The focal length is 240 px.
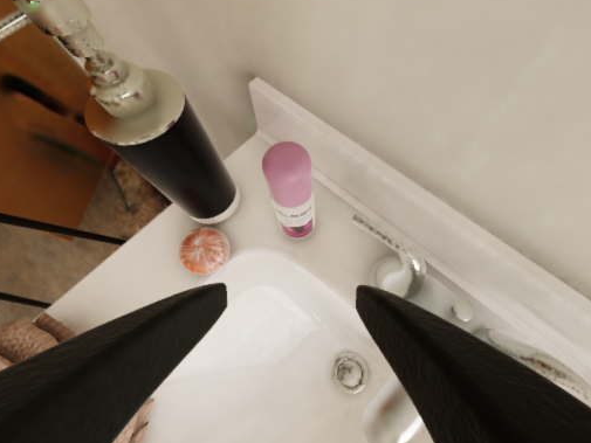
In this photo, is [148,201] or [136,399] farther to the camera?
[148,201]

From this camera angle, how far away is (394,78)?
17.1cm

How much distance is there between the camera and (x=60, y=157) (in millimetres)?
1249

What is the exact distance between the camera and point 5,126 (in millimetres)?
1057

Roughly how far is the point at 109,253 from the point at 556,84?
156.9 cm

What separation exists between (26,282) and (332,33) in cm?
174.1

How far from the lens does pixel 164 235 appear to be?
28.7 cm

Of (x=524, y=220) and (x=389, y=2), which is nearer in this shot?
(x=389, y=2)

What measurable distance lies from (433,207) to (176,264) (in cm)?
26.6

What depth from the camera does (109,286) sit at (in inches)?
10.50

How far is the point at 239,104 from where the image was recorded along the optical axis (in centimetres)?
37.2

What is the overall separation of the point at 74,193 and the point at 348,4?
63.34 inches

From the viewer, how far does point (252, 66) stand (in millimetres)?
283

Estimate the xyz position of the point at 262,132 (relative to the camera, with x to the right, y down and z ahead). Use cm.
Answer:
(-4.1, -11.2, 33.5)

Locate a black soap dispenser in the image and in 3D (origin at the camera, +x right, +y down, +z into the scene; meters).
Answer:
[179,149], at (-0.082, -0.049, 0.187)

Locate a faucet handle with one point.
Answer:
(400, 277)

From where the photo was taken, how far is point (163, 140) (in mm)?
175

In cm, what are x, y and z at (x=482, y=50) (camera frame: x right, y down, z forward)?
(9.6, -8.5, 12.6)

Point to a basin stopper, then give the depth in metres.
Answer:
(351, 374), 0.315 metres

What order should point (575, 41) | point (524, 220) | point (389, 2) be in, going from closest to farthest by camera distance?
point (575, 41) < point (389, 2) < point (524, 220)
